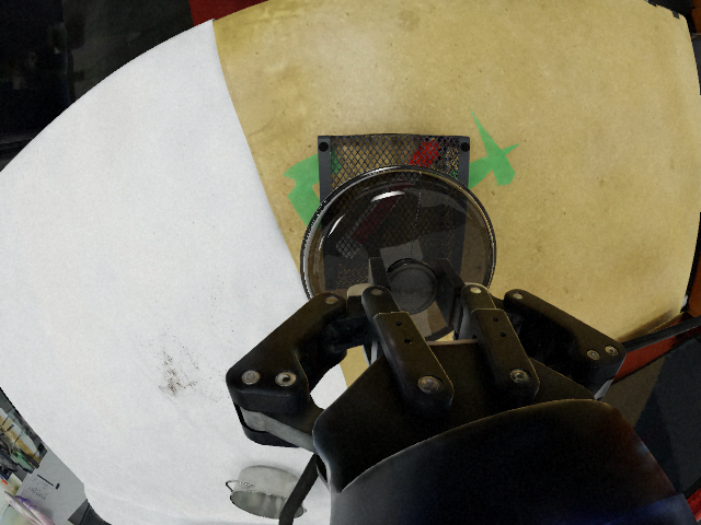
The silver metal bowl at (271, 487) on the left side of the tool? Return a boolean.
True
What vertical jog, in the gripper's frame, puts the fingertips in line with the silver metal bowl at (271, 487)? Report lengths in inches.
Down: 15.2 inches
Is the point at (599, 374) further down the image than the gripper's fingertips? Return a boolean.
True
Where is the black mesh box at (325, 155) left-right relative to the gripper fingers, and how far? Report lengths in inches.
Left: 1.8 inches
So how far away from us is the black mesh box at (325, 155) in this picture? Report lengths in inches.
7.6 inches
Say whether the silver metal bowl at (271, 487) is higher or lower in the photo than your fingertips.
Lower
